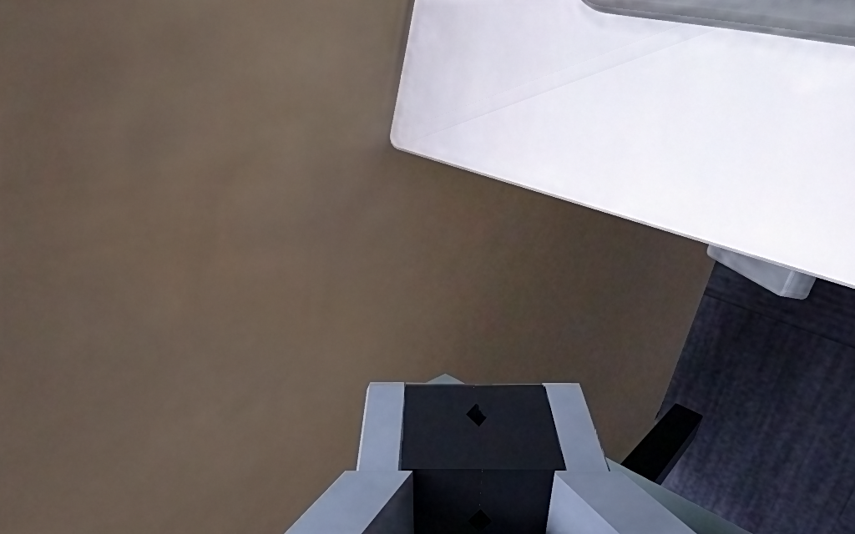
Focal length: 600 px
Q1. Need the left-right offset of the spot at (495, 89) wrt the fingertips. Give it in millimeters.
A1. 12 right

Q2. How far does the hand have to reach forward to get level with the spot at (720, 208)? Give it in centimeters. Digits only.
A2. 5.2

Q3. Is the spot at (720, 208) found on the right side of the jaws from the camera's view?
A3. Yes.

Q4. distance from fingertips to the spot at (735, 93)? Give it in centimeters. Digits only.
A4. 8.8

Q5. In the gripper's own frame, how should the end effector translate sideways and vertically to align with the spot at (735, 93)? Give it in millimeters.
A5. 57 right, 32 up

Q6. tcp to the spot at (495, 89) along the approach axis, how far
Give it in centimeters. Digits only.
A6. 9.4

